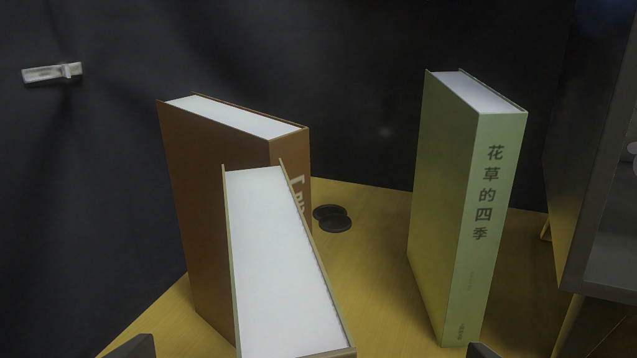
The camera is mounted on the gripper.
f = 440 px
Question: which one closer to camera, the dark olive-brown book at (293, 319) or the green book at (438, 250)? Answer in a sentence.
Answer: Of the green book at (438, 250) and the dark olive-brown book at (293, 319), the one nearer the lens is the dark olive-brown book.

Question: Estimate the camera's range to pixel (40, 102). Answer in a sentence.
Answer: Pixel (40, 102) sits 80 centimeters from the camera.

Question: Which of pixel (234, 137) and pixel (124, 250) is at the front, depth-wise? Answer in a sentence.
Answer: For pixel (234, 137) versus pixel (124, 250), closer to the camera is pixel (234, 137).

Question: Measure the straight-line distance from the dark olive-brown book at (293, 319) to the green book at (438, 250). Answer in a sentence.
Answer: The distance from the dark olive-brown book at (293, 319) to the green book at (438, 250) is 35 centimeters.

Question: I want to know how far pixel (103, 257) is from the camera. Answer in a sentence.
Answer: The estimated depth of pixel (103, 257) from the camera is 103 centimeters.

Question: What's the z-distance of pixel (466, 166) from the camera? Answer in a sentence.
Answer: From the viewpoint of this photo, pixel (466, 166) is 39 centimeters away.

